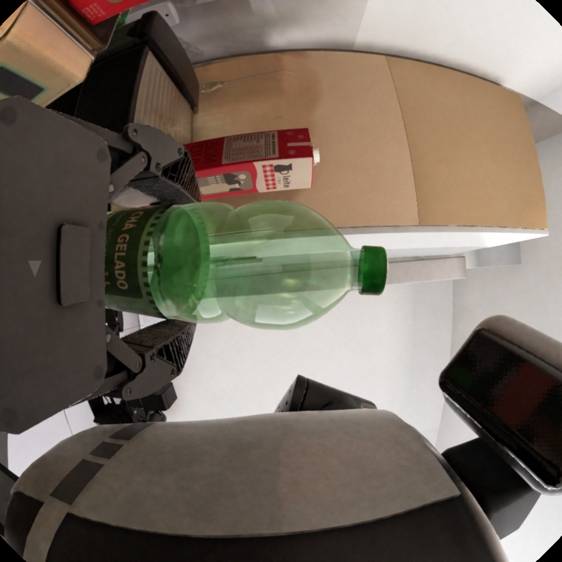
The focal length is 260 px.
Comparing how far the red milk carton seen at (282, 162) and the green plastic bottle seen at (252, 287) are from the camera, the farther is the red milk carton.
Checking the spot at (337, 504) against the spot at (469, 121), the farther from the camera turns out to be the spot at (469, 121).
The depth gap between the spot at (312, 159) and the farther spot at (503, 260) is 70.8 cm.
The camera is separated from the spot at (487, 254) by 104.0 cm.
